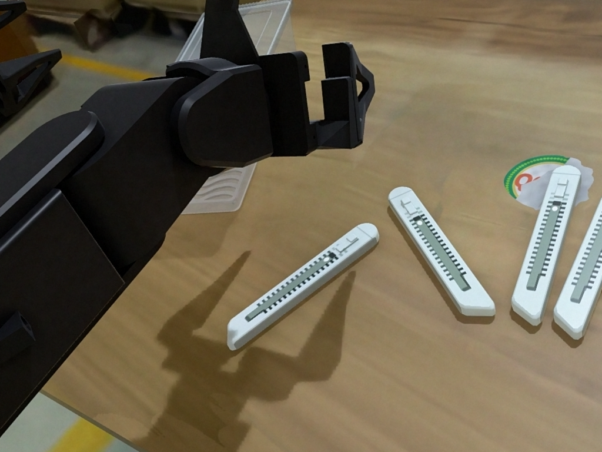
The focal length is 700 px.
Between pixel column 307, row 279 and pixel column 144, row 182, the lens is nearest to pixel column 144, row 182.
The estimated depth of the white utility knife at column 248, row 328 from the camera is 54.3 centimetres.
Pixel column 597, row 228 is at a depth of 51.4 centimetres.
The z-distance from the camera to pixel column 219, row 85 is 39.0 centimetres.
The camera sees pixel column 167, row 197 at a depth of 37.1 centimetres.
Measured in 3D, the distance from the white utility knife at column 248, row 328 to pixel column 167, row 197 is 19.9 centimetres.
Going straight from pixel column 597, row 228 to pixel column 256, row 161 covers 26.3 centimetres.
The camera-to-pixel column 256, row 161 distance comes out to 42.6 centimetres.
